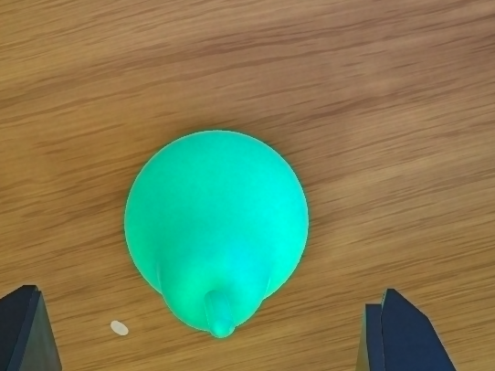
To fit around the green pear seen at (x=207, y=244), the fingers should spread 3.9cm.
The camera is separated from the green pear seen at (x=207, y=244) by 13.0cm.
